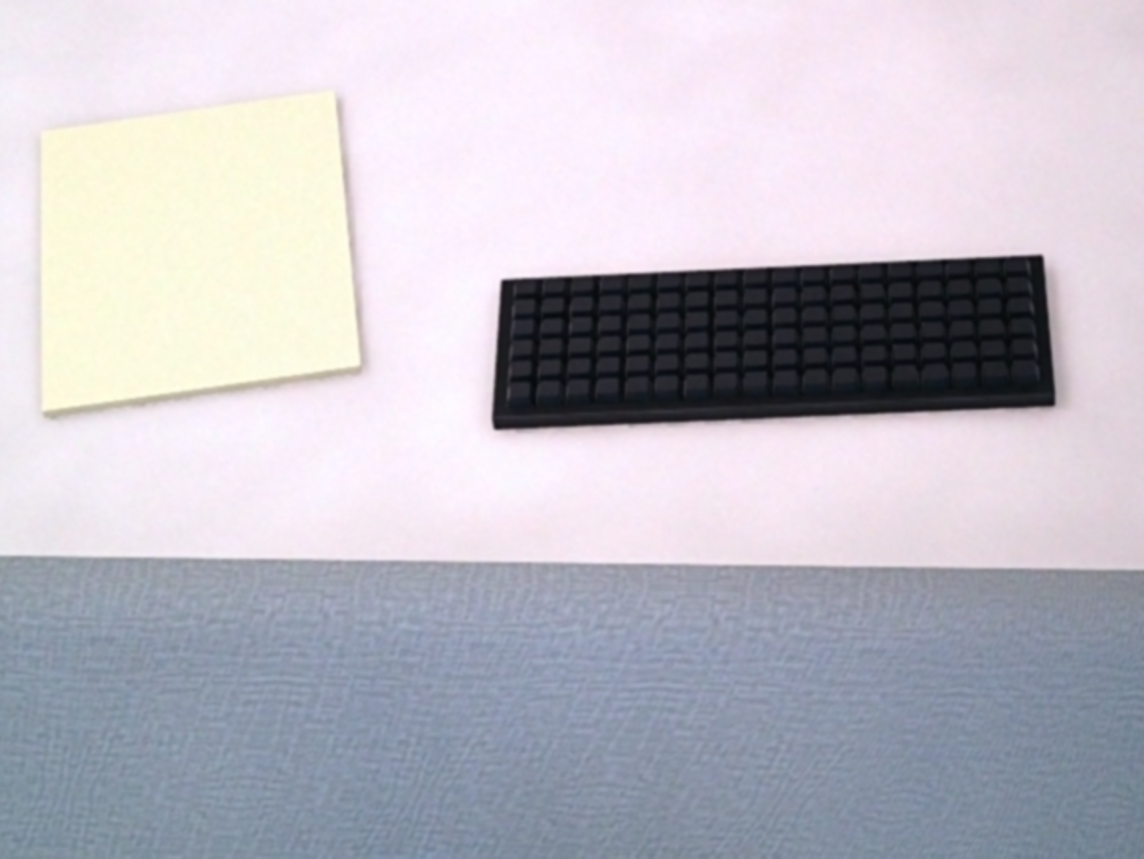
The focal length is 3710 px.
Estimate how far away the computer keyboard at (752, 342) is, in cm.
239.3
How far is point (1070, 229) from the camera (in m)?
2.48
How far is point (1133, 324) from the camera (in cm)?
240.6
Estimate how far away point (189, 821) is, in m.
2.10
